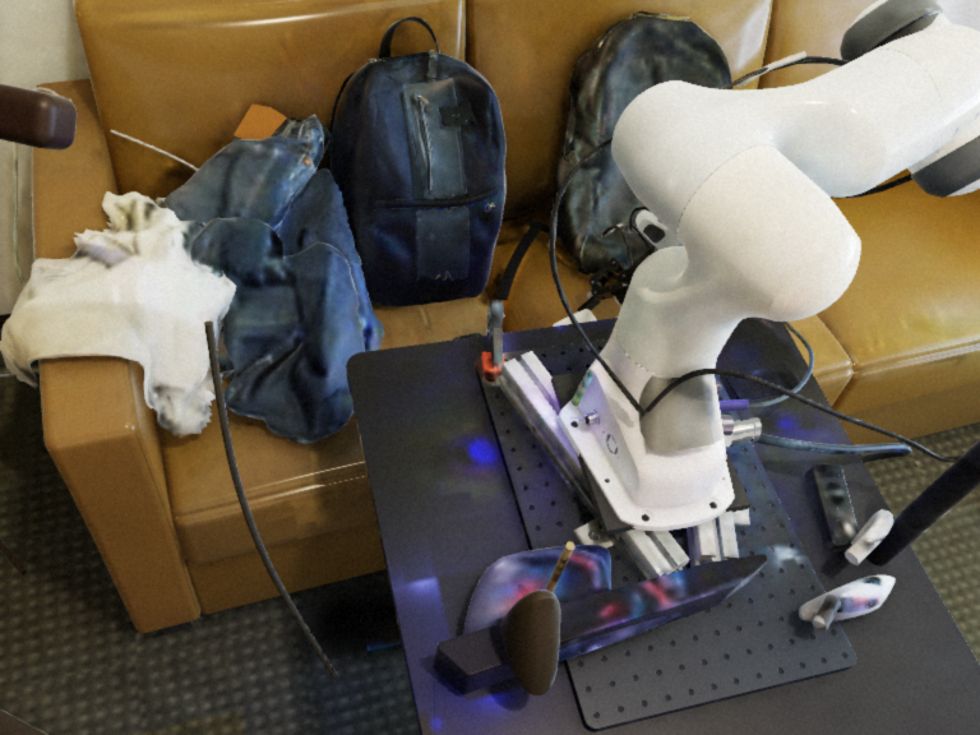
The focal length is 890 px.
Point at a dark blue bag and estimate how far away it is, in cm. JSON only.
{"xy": [391, 144], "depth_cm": 137.5}
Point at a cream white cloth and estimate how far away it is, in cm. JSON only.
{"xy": [162, 292], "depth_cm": 118.9}
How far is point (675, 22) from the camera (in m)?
1.555
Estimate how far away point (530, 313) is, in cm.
157.3
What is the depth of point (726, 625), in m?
0.946
